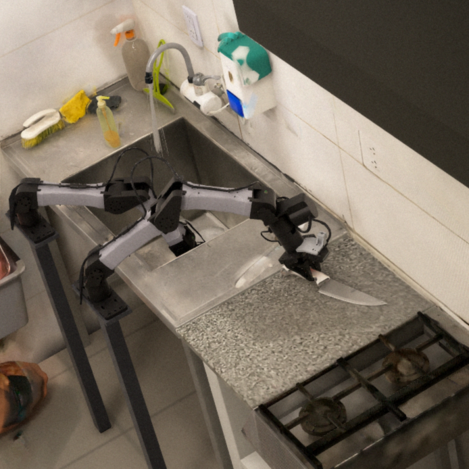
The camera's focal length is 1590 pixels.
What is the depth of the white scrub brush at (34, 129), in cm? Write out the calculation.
Physical size ≈ 14.3 cm
Edge pixels: (21, 139), (59, 114)
Size in the image = √((59 − 21)² + (139 − 114)²) = 45 px
Depth = focal length × physical size / size in the image = 1590 × 14.3 / 45 = 505.3 cm
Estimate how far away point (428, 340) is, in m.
3.90
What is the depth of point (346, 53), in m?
2.87
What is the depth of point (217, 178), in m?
4.90
